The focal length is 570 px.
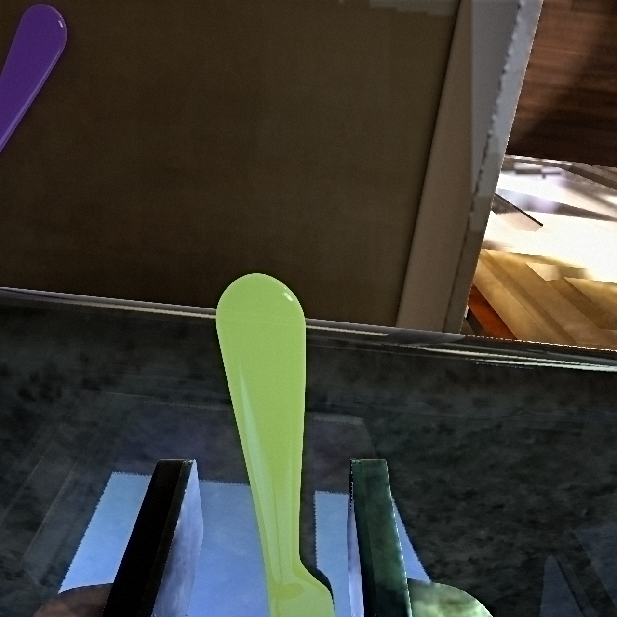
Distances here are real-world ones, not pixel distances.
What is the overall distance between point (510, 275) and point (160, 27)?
0.711ft

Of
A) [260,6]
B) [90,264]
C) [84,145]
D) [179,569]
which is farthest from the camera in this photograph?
[90,264]

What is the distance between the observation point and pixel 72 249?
0.324 meters

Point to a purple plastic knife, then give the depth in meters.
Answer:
(24, 85), 0.281 meters

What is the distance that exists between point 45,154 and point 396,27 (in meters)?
0.192

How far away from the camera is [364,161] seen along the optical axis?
12.02 inches

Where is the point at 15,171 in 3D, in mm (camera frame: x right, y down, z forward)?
(-157, -73, 306)

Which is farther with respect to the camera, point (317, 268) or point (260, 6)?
point (317, 268)

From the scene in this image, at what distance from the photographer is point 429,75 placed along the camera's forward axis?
0.946 ft

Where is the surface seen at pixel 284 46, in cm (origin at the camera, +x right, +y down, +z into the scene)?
(-1.2, -12.9, 28.2)

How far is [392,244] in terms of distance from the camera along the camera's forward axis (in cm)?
32.5

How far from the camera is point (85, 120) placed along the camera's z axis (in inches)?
11.63

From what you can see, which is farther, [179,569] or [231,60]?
[231,60]

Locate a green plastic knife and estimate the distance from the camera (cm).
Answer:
(273,401), 14.5 cm

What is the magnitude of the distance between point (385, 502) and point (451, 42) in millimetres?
251

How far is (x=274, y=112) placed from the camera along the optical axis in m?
0.295

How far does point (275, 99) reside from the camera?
11.50 inches

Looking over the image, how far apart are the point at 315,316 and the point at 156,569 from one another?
0.259 meters

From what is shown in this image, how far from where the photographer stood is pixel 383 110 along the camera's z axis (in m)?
0.295
